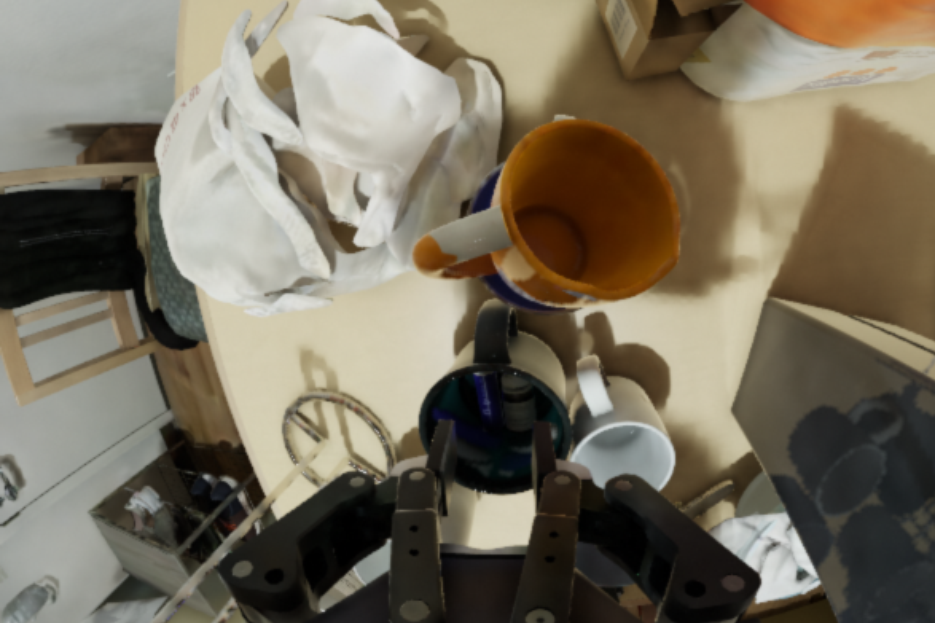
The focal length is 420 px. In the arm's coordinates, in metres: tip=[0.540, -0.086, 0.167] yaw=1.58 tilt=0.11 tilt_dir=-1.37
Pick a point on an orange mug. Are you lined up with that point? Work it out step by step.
Orange mug: at (556, 244)
Where the gripper would land: (525, 322)
Gap right in the picture ~ 0.025 m
Gap up in the picture ~ 0.070 m
Picture right, in the arm's axes = (cos(yaw), sin(yaw)) = (cos(1.58), sin(1.58)) = (-0.009, 1.000)
Picture up, in the arm's axes = (-sin(yaw), cos(yaw)) = (-1.000, -0.009)
Move = gap right * picture right + gap up * picture up = 0.025 * (-0.009, 1.000) + 0.070 * (-1.000, -0.009) = (-0.070, 0.024) m
Goal = tip + move = (0.540, -0.086) + (-0.070, 0.024) = (0.470, -0.062) m
Length of the move = sqrt((-0.070)**2 + 0.024**2) = 0.074 m
Lined up (within 0.02 m)? 0.074 >= 0.02, so no
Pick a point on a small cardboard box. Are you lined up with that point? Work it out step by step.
Small cardboard box: at (660, 16)
Where the gripper would land: (525, 322)
Gap right in the picture ~ 0.084 m
Gap up in the picture ~ 0.207 m
Picture right, in the arm's axes = (cos(yaw), sin(yaw)) = (cos(1.58), sin(1.58)) = (-0.009, 1.000)
Picture up, in the arm's axes = (-sin(yaw), cos(yaw)) = (-1.000, -0.009)
Move = gap right * picture right + gap up * picture up = 0.084 * (-0.009, 1.000) + 0.207 * (-1.000, -0.009) = (-0.208, 0.082) m
Goal = tip + move = (0.540, -0.086) + (-0.208, 0.082) = (0.332, -0.004) m
Length of the move = sqrt((-0.208)**2 + 0.082**2) = 0.224 m
Lined up (within 0.02 m)? 0.224 >= 0.02, so no
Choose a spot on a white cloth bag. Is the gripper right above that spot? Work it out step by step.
White cloth bag: at (408, 168)
Where the gripper would land: (525, 322)
Gap right in the picture ~ -0.067 m
Gap up in the picture ~ 0.119 m
Picture right, in the arm's axes = (cos(yaw), sin(yaw)) = (cos(1.58), sin(1.58)) = (-0.009, 1.000)
Picture up, in the arm's axes = (-sin(yaw), cos(yaw)) = (-1.000, -0.009)
Move = gap right * picture right + gap up * picture up = -0.067 * (-0.009, 1.000) + 0.119 * (-1.000, -0.009) = (-0.118, -0.068) m
Goal = tip + move = (0.540, -0.086) + (-0.118, -0.068) = (0.422, -0.154) m
Length of the move = sqrt((-0.118)**2 + (-0.068)**2) = 0.136 m
Lined up (within 0.02 m)? 0.136 >= 0.02, so no
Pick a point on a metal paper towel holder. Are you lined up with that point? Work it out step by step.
Metal paper towel holder: at (285, 435)
Where the gripper would land: (525, 322)
Gap right in the picture ~ -0.253 m
Gap up in the picture ~ -0.135 m
Picture right, in the arm's axes = (cos(yaw), sin(yaw)) = (cos(1.58), sin(1.58)) = (-0.009, 1.000)
Picture up, in the arm's axes = (-sin(yaw), cos(yaw)) = (-1.000, -0.009)
Move = gap right * picture right + gap up * picture up = -0.253 * (-0.009, 1.000) + (-0.135) * (-1.000, -0.009) = (0.137, -0.252) m
Goal = tip + move = (0.540, -0.086) + (0.137, -0.252) = (0.677, -0.338) m
Length of the move = sqrt(0.137**2 + (-0.252)**2) = 0.287 m
Lined up (within 0.02 m)? 0.287 >= 0.02, so no
